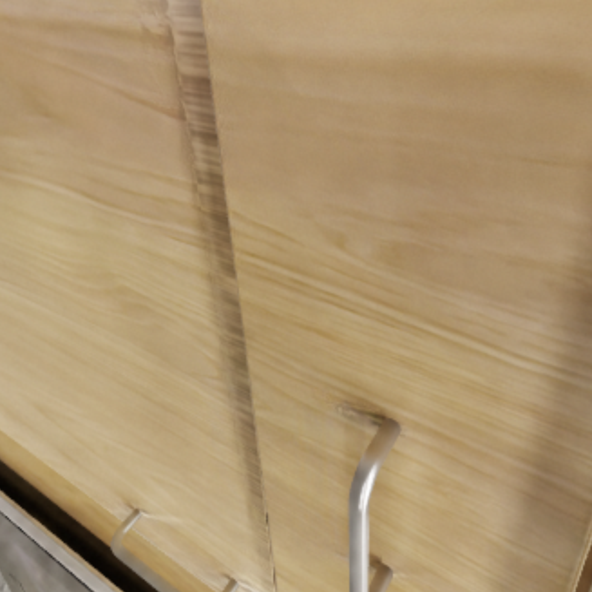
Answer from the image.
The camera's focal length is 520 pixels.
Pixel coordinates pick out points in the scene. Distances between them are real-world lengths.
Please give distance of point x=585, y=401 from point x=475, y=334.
It's about 1.4 inches.
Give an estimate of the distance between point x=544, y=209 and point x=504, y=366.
Somewhere around 2.3 inches.
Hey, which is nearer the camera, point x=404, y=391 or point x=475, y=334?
Point x=475, y=334 is in front.
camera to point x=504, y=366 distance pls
Roughly 6.7 inches.
